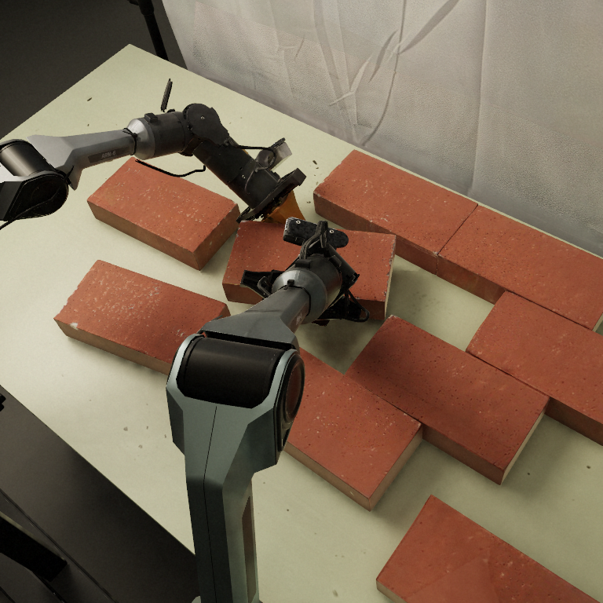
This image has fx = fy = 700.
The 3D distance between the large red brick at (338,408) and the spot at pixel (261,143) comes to 23.2 in.
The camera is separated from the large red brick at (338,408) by 35.7 in.
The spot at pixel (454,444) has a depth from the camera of 34.2 in.
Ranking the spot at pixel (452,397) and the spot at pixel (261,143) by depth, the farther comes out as the spot at pixel (261,143).
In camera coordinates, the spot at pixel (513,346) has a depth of 36.6 in.
